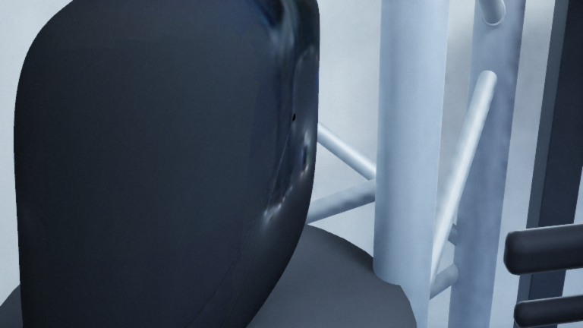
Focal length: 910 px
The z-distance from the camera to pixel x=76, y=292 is 56.0 centimeters.
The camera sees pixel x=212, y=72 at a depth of 51.0 centimeters.
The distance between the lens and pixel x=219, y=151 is 52.7 centimeters.
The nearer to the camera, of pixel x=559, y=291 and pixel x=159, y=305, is pixel x=159, y=305.
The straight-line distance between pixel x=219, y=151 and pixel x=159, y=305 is 10.4 centimeters.
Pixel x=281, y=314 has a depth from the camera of 73.2 centimeters.
